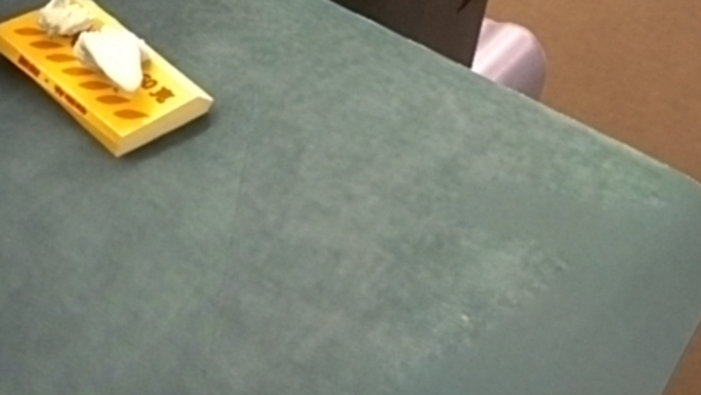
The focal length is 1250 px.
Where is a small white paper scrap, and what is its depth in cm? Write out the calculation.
Pixel: (68, 20)
Edge pixels: (48, 36), (78, 5)
Size in the image = √((78 - 48)² + (36 - 5)²) = 43 px
Real size ≈ 3.0 cm
Depth = focal length · real size / size in the image = 1250 · 3.0 / 43 = 87.2 cm
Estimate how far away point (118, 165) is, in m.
0.81
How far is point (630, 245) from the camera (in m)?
0.82
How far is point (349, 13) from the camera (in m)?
1.00
